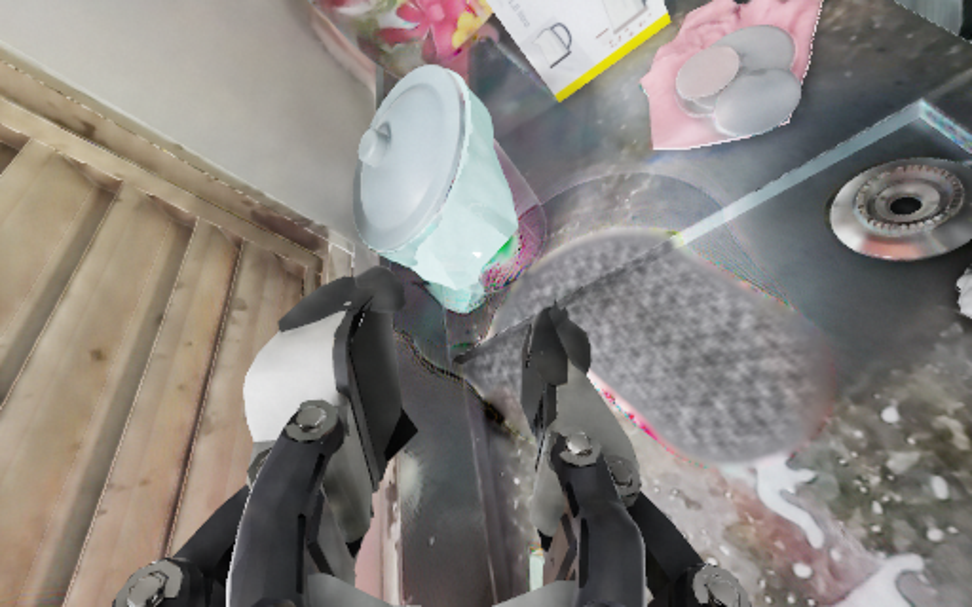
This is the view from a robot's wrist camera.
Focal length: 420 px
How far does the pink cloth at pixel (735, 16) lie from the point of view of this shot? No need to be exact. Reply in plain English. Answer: Around 43 cm.
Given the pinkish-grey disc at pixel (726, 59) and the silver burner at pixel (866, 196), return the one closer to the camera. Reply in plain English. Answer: The nearer one is the silver burner.
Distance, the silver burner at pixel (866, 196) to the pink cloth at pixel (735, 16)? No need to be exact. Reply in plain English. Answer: Somewhere around 24 cm.
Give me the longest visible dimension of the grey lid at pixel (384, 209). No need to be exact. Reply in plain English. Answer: Probably 18 cm.
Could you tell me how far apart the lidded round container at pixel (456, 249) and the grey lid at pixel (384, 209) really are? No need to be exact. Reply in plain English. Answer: Roughly 8 cm.
